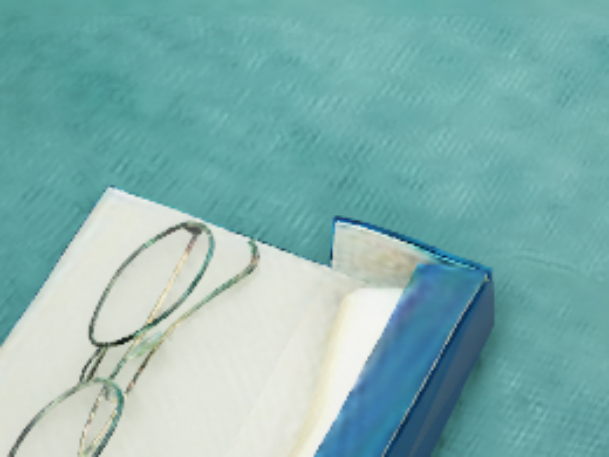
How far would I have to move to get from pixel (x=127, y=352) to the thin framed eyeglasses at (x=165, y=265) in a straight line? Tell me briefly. About 3.2 cm apart.
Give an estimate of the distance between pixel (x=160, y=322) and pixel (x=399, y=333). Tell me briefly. Roughly 9.0 cm in a straight line.
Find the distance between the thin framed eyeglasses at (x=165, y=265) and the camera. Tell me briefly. Depth: 71.0 cm.
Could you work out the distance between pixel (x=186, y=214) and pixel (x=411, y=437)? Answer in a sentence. They're about 13.2 cm apart.
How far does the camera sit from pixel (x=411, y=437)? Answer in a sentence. Its depth is about 67.5 cm.
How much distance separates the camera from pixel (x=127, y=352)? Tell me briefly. About 71.1 cm.
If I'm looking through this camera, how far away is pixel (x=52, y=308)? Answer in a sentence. It's about 72.7 cm away.
